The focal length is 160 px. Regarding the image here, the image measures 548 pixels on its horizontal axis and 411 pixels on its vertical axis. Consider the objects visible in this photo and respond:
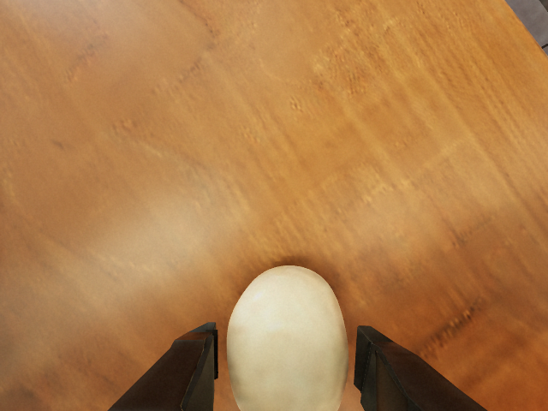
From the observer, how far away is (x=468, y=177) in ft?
0.265

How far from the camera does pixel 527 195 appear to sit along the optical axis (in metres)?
0.080

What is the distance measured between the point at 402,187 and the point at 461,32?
3.28 inches

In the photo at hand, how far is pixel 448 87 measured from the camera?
0.082m

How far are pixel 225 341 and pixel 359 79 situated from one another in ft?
0.480

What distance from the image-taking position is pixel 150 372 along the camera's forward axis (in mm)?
41

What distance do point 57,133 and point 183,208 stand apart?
7.5 cm

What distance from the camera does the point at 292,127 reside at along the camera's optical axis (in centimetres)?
8.2

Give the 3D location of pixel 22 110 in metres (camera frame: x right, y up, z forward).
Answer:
(-0.128, 0.048, 0.083)

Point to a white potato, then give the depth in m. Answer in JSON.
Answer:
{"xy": [302, 366], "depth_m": 0.048}

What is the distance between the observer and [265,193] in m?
0.082

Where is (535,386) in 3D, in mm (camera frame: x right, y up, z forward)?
(126, -87, 79)

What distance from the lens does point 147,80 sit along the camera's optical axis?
0.083 metres

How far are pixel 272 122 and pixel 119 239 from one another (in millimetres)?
96

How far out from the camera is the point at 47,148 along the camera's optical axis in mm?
83
